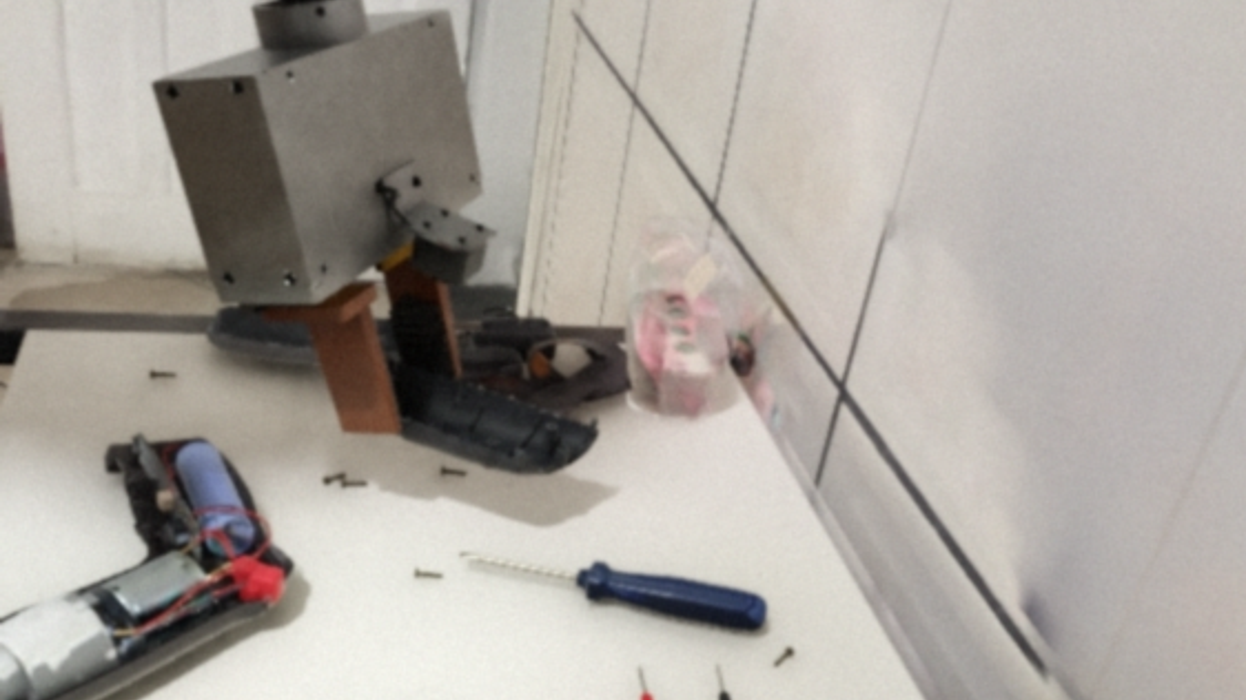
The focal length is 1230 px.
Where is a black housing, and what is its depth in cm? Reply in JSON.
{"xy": [550, 448], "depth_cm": 55.3}
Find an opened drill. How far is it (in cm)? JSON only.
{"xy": [140, 619], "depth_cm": 43.9}
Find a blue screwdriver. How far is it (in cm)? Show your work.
Position in the image: (717, 605)
Edges: (461, 553), (766, 614)
Size in pixels = sqrt((766 - 461)**2 + (614 - 553)**2) = 311 px
Actual size ~ 13.5 cm
Depth = focal length * actual size / size in pixels = 1230 * 13.5 / 311 = 53.4 cm
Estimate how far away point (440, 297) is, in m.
0.55
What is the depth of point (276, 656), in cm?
47.3
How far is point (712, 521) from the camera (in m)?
0.60
